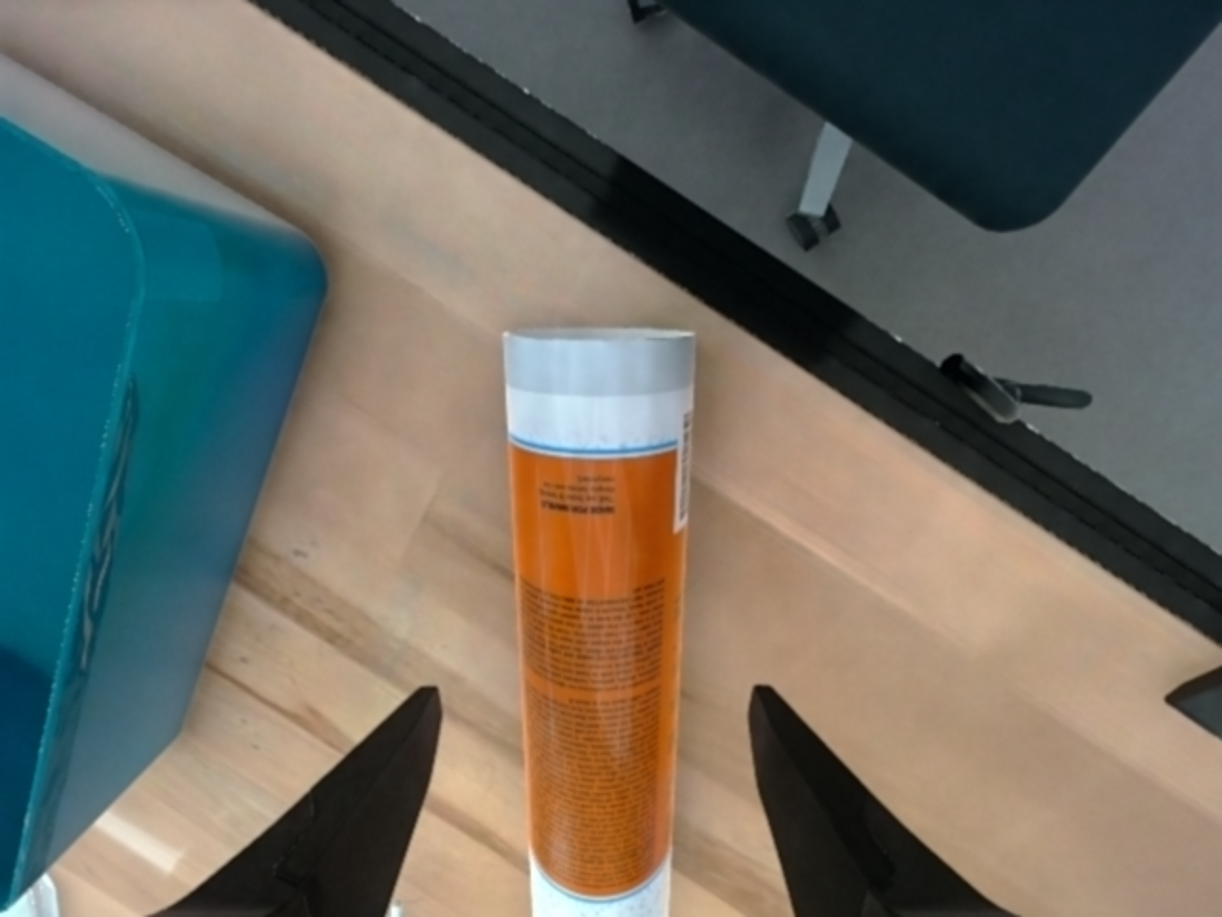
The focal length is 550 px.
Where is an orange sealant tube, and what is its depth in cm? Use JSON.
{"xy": [619, 614], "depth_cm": 13.4}
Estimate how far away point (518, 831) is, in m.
0.23
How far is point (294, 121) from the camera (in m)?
0.16
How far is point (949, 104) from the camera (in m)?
0.40
